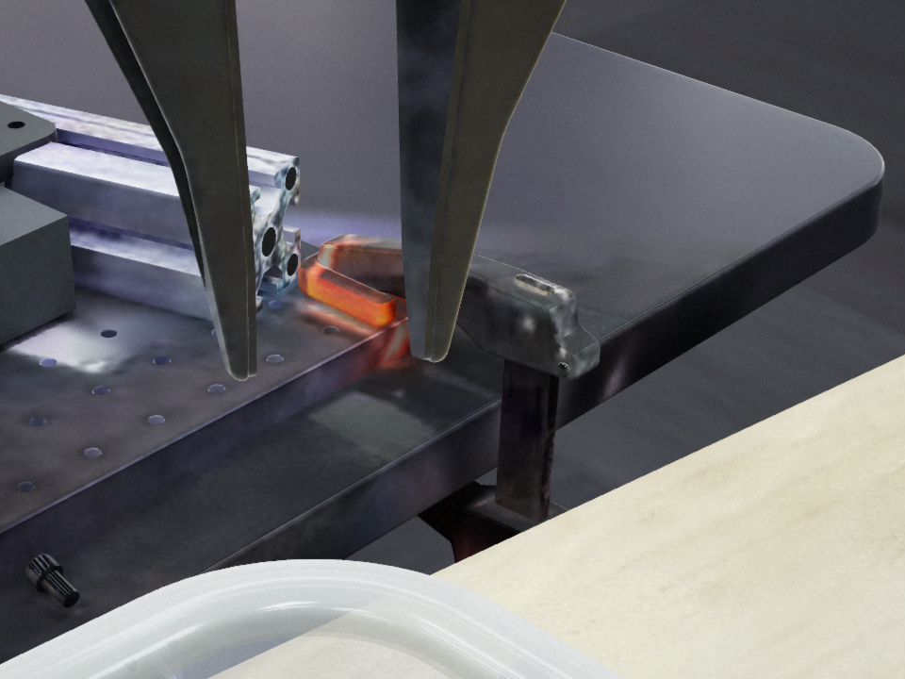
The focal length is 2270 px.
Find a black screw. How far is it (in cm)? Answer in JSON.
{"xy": [44, 572], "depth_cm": 62.8}
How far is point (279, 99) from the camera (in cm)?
93.2
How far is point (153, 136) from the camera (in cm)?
76.3
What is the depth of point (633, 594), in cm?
59.5
